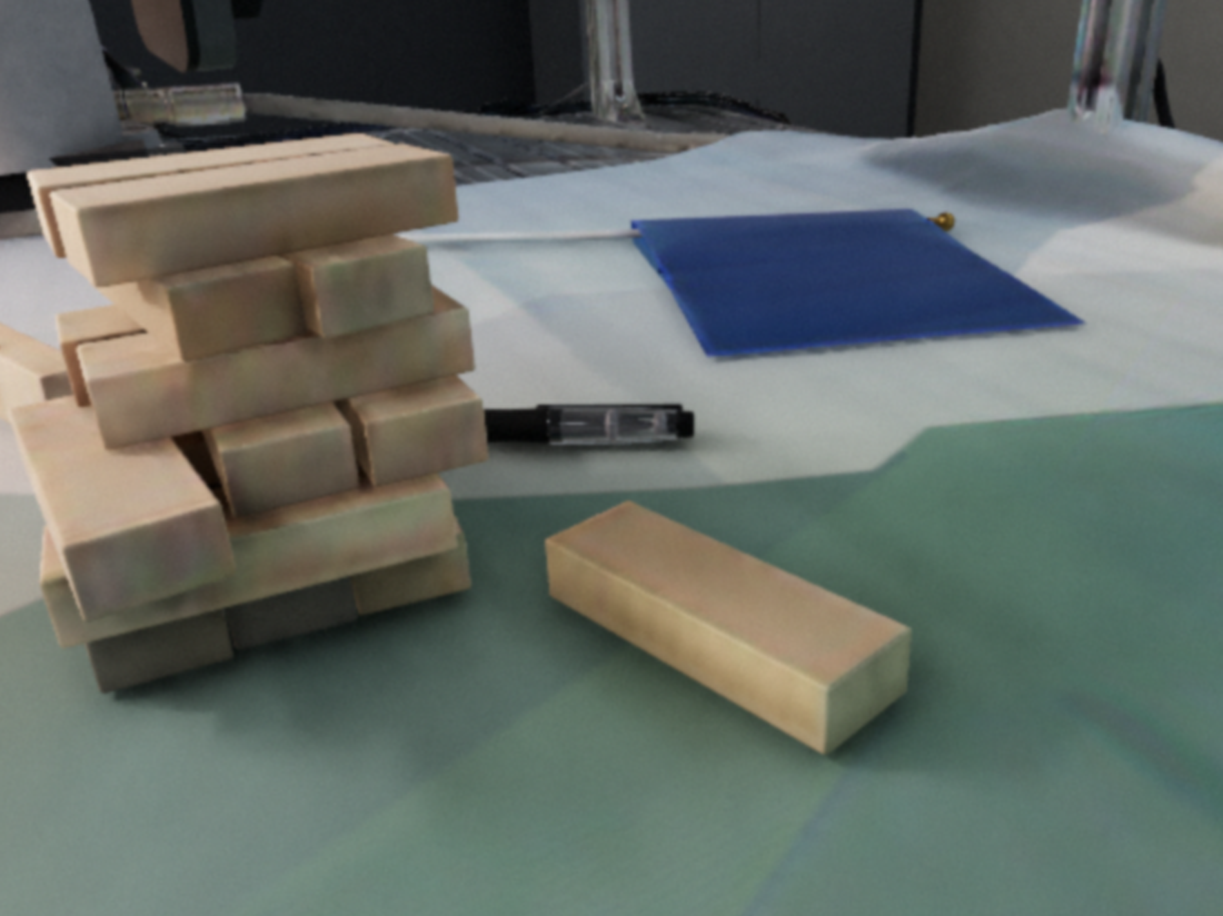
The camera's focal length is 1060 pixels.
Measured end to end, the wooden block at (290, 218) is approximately 77 millimetres.
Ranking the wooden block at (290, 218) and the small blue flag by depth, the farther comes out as the small blue flag.
